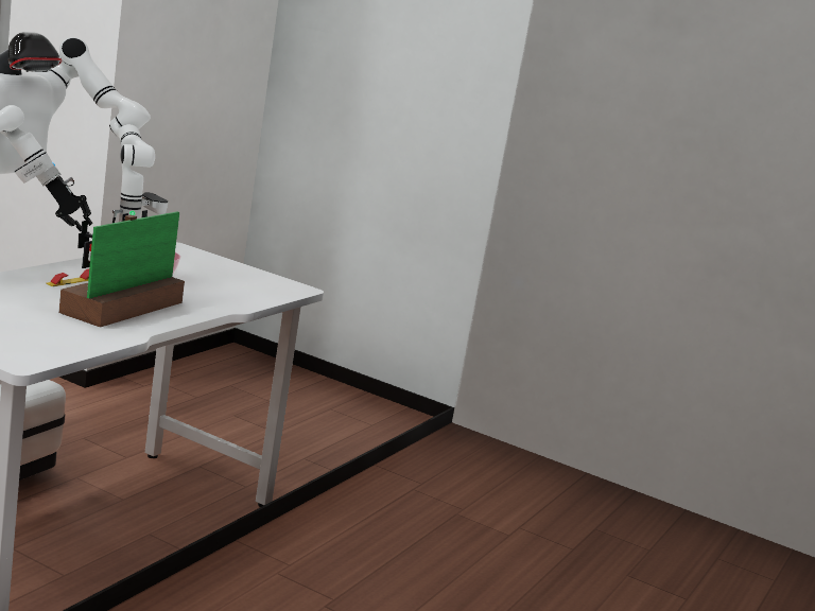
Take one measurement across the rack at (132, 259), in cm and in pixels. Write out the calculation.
Actual span ~ 25.3 cm
Edge pixels: (115, 222), (123, 320)
Apparent span = sqrt((123 - 115)**2 + (320 - 222)**2) = 98 px
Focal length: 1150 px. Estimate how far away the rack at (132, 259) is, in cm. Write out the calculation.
Depth = focal length * actual span / apparent span = 1150 * 25.3 / 98 = 296.9 cm
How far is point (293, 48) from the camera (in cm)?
476.0
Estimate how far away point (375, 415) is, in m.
4.626
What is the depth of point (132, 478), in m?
3.743
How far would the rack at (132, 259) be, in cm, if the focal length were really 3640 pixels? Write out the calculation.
Depth = focal length * actual span / apparent span = 3640 * 25.3 / 98 = 939.7 cm
